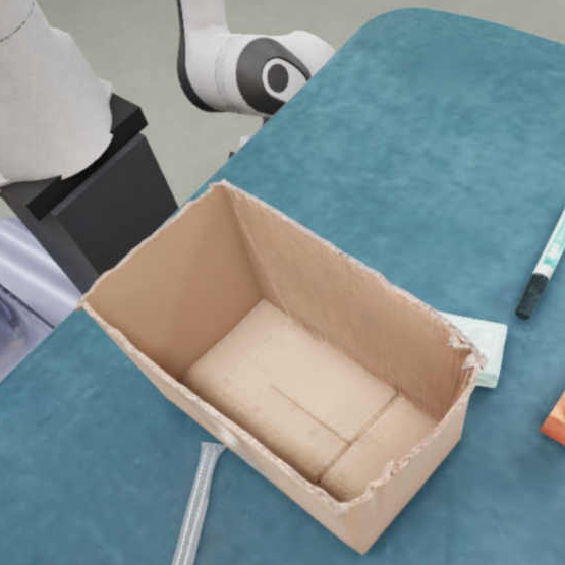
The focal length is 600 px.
The cardboard box at (238, 337) is roughly 15 cm across.
Judging from the image, the cardboard box at (238, 337) is about 26 cm long.
Looking through the camera, the cardboard box at (238, 337) is about 54 cm away.
